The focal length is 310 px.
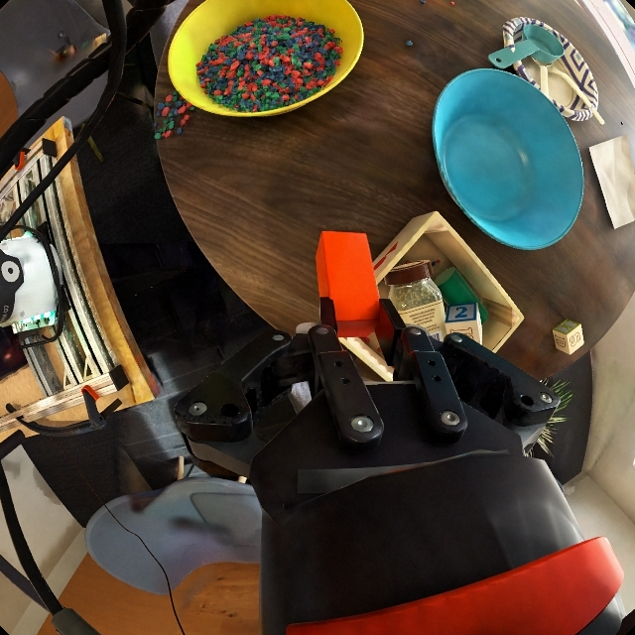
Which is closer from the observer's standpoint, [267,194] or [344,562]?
[344,562]

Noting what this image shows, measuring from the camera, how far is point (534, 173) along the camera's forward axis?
0.832ft

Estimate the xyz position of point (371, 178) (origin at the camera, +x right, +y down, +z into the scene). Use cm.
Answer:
(5.3, -13.6, 27.4)

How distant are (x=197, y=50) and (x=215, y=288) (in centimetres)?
120.7

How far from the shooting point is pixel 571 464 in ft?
2.860

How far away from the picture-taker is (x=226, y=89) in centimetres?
21.7

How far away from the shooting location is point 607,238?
277 mm

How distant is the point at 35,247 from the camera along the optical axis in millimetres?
348

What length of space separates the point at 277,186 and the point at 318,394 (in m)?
0.238

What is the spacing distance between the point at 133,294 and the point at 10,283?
1022mm

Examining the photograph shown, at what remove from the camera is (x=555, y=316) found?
30.2 centimetres

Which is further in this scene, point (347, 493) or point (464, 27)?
point (464, 27)

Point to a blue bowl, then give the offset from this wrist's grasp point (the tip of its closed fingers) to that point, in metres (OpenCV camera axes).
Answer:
(485,156), offset (0.160, -0.170, 0.086)

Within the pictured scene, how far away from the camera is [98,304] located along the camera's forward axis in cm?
44.8

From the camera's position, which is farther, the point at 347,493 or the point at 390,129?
the point at 390,129

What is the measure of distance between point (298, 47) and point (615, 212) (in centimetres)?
44.8

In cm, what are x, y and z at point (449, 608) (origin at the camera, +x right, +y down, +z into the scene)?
(1.6, 3.4, 2.2)

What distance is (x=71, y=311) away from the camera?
1.343 feet

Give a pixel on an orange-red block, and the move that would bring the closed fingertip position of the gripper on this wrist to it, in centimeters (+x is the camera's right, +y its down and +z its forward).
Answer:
[360,289], offset (0.3, -1.3, -0.5)
